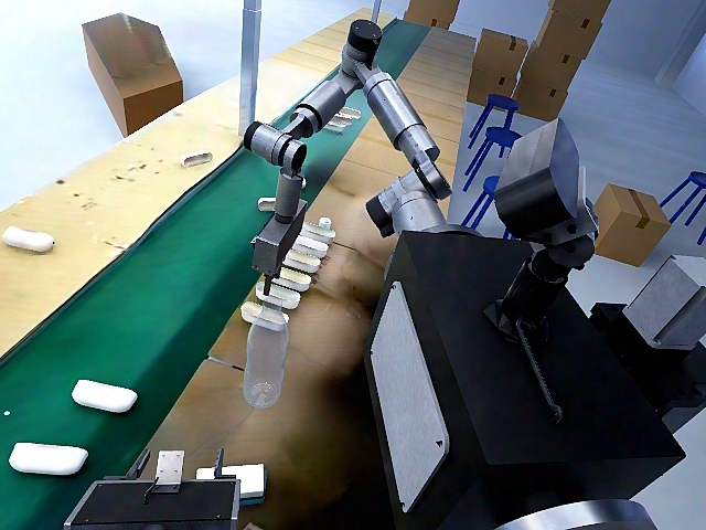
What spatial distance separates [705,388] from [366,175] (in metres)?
1.341

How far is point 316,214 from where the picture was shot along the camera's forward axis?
4.694ft

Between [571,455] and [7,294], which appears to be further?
[7,294]

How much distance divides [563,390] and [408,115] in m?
0.543

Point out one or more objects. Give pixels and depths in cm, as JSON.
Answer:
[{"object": "grey metal post", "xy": [254, 13], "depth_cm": 147.1}, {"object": "clear bottle", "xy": [264, 343], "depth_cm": 74.6}]

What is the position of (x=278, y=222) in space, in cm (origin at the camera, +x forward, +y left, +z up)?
(83.4, 13.9, 8.0)

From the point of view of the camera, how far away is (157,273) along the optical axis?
3.684ft

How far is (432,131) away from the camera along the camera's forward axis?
2.197 m

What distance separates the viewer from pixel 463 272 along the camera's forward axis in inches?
19.43

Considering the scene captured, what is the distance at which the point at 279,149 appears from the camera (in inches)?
29.06

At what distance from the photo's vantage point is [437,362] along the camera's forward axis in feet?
1.354

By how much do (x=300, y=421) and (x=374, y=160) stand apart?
121.5 centimetres

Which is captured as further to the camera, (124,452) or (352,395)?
(352,395)

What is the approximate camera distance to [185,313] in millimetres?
1043

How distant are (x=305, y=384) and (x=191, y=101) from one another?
149.7 centimetres

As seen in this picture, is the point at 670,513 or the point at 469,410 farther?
the point at 670,513

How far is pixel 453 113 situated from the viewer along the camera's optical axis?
2482 mm

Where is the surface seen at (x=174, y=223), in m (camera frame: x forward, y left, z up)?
(1.288, 0.515, 0.120)
